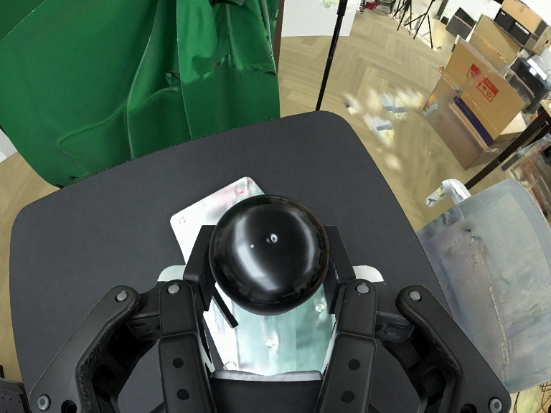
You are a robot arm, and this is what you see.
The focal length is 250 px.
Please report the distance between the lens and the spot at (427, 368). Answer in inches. 2.3 in or so.
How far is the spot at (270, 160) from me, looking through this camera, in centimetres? Somewhere near 38.3 cm.
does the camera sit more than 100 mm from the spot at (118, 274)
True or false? True
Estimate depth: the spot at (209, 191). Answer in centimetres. It's about 35.4 cm away.
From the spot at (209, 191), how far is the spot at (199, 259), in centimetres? roughly 27.0 cm
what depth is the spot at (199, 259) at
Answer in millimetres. I'd estimate 95 mm.
